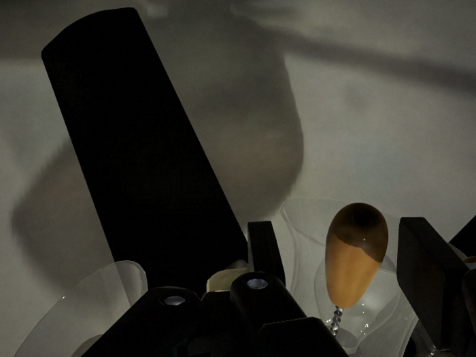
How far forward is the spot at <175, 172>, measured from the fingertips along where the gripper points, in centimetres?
41.8 centimetres ahead.
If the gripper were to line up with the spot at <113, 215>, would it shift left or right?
Confirmed: left.
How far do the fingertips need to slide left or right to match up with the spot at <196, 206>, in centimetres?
6.0 centimetres to the left to line up with the spot at <196, 206>.
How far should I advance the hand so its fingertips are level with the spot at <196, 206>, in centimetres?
37.9 centimetres or so.
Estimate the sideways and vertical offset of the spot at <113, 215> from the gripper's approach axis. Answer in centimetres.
The in-plane displacement from the gripper axis to the spot at <113, 215> amounts to 14.9 centimetres to the left and 14.5 centimetres down.
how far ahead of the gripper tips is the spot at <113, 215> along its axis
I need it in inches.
Close to 15.5 inches.
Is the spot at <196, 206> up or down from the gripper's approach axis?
In the gripper frame, pointing straight at the spot at <196, 206> requires the gripper to move down.
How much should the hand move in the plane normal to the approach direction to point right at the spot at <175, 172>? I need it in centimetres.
In gripper coordinates, pointing the fingers straight at the spot at <175, 172> calls for a shift of 8.5 centimetres to the left and 10.4 centimetres down.
